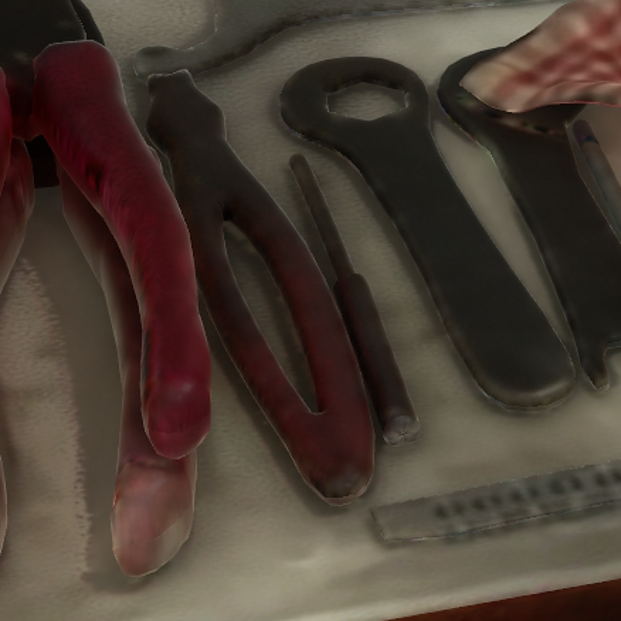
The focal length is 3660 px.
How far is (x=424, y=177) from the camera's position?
2.861 feet

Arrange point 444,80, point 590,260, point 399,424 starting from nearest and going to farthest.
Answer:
point 399,424
point 590,260
point 444,80

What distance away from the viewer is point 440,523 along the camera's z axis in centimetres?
76.8

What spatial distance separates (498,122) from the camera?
0.890 m

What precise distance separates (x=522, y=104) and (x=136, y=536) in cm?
18.7

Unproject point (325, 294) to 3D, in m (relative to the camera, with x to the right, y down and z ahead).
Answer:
(0.003, -0.004, 0.827)

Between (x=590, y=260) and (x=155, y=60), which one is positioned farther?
(x=155, y=60)

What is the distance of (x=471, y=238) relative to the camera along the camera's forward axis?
85.0 centimetres

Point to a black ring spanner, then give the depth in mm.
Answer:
[482,339], 818 mm

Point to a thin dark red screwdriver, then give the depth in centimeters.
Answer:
(384, 390), 79.7 centimeters

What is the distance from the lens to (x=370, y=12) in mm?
941

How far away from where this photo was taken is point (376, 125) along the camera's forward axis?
2.926 ft

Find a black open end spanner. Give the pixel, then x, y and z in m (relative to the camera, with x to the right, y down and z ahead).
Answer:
(545,177), at (0.056, -0.031, 0.870)

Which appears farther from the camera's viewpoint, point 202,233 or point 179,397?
point 202,233

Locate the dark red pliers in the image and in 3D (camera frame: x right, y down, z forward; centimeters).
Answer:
(202, 194), at (-2.6, -2.7, 86.2)

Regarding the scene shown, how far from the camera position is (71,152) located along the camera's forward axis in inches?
32.43

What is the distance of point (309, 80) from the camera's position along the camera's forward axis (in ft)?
2.986

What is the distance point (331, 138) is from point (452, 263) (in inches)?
2.43

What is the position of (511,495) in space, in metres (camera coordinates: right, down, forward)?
(0.042, 0.039, 0.775)

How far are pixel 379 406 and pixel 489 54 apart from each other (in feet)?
0.495

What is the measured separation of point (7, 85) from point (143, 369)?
0.118m
